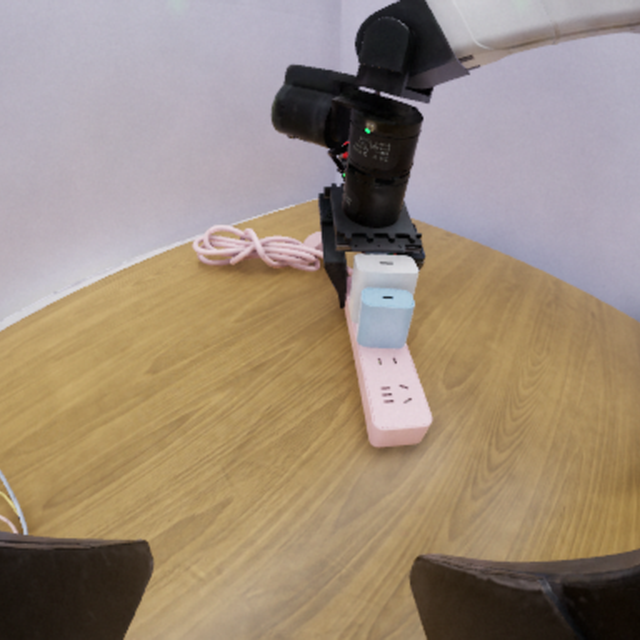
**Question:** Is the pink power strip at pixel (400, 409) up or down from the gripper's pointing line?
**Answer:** Go down.

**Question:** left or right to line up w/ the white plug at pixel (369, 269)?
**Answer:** My answer: right.

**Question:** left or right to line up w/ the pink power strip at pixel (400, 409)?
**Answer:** My answer: right.

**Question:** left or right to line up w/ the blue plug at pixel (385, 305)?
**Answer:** My answer: right.

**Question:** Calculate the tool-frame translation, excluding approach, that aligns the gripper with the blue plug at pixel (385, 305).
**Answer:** It's 6.7 cm to the right and 4.2 cm up in the gripper's frame.

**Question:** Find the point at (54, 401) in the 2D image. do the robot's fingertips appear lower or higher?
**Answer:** The robot's fingertips are lower in the 2D image.

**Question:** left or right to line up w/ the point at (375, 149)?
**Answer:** My answer: right.

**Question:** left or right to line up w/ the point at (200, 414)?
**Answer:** My answer: left.

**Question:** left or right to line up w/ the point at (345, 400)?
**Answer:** My answer: right.

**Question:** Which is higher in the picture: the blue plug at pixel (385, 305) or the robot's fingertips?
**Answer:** In the picture, the blue plug at pixel (385, 305) appears higher than the robot's fingertips.

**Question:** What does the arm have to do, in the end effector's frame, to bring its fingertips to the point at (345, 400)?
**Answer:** The fingertips will meet the point at (345, 400) after a gripper-frame move of 3.9 cm to the right, 3.8 cm down and 19.5 cm forward.

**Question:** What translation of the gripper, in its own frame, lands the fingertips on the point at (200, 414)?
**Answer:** The fingertips will meet the point at (200, 414) after a gripper-frame move of 8.0 cm to the left, 4.5 cm down and 17.9 cm forward.

